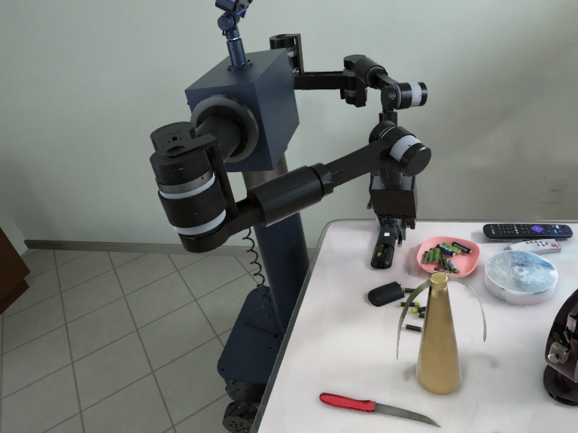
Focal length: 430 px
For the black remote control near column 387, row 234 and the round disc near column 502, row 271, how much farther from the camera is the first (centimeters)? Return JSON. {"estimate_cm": 21.5}
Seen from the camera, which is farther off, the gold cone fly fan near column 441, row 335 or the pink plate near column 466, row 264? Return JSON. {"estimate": "pink plate"}
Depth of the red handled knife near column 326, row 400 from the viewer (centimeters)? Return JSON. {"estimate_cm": 79.5}
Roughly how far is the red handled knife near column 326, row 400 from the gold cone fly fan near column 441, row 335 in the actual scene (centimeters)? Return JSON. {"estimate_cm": 25.0}
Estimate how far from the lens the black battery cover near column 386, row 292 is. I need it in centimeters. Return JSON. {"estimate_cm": 98.1}
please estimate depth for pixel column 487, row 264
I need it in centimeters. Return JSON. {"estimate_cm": 96.5}
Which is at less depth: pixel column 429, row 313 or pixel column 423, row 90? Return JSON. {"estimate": "pixel column 429, row 313"}
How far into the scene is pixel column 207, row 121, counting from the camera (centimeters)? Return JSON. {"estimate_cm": 94.6}
